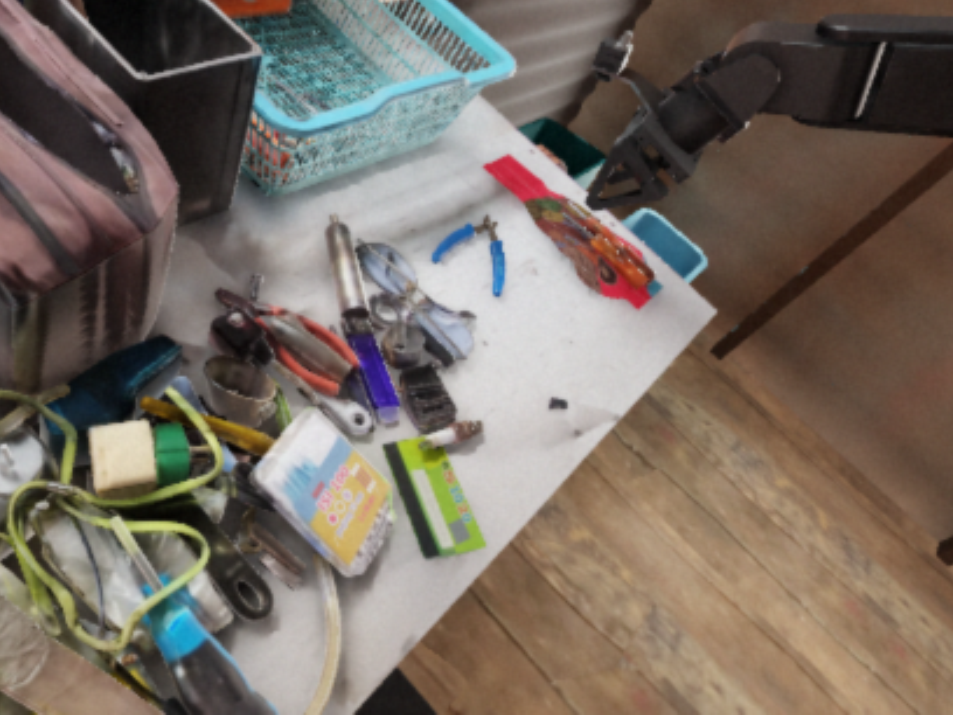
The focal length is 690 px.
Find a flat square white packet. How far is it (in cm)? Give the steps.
Location: (344, 512)
Opposite edges: (277, 439), (381, 544)
Span in pixels = √((381 - 277)² + (544 - 439)²) = 148 px
True span ≈ 9.8 cm
Depth = focal length × true span / span in pixels = 690 × 9.8 / 148 = 45.7 cm
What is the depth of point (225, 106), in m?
0.497
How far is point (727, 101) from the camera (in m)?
0.573
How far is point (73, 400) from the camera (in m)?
0.396
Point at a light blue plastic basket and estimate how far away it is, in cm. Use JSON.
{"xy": [360, 110], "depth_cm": 56.6}
